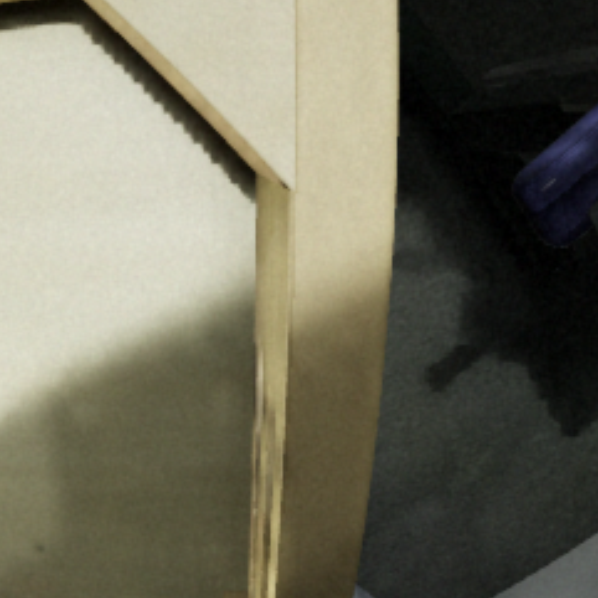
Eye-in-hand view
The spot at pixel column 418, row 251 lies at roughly eighty-eight centimetres from the camera.
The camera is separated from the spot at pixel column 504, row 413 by ninety-seven centimetres.
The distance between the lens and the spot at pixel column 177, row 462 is ten centimetres.
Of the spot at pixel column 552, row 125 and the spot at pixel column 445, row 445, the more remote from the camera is the spot at pixel column 445, row 445.
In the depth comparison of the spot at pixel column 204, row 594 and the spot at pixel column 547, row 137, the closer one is the spot at pixel column 204, row 594.
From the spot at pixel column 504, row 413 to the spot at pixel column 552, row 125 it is fifty-nine centimetres.
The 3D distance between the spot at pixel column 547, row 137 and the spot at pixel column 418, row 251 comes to thirty-six centimetres.
